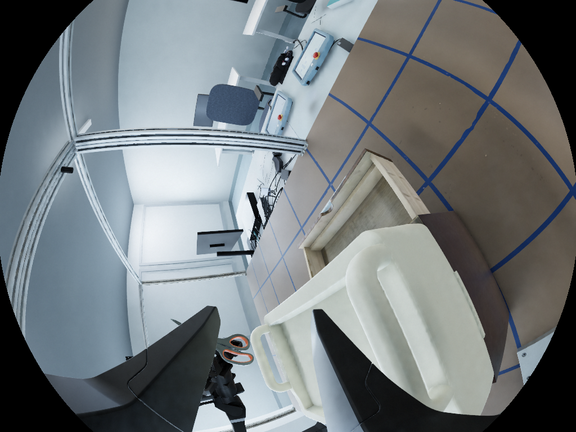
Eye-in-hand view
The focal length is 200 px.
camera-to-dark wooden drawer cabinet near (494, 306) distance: 16.4 centimetres
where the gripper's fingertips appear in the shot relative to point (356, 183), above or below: below
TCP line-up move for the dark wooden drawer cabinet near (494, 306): right by 32.3 centimetres, then down by 11.6 centimetres
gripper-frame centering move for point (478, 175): right by 37.7 centimetres, then up by 6.6 centimetres
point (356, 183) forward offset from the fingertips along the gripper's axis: 32.7 centimetres
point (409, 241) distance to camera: 16.0 centimetres
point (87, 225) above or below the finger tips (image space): above
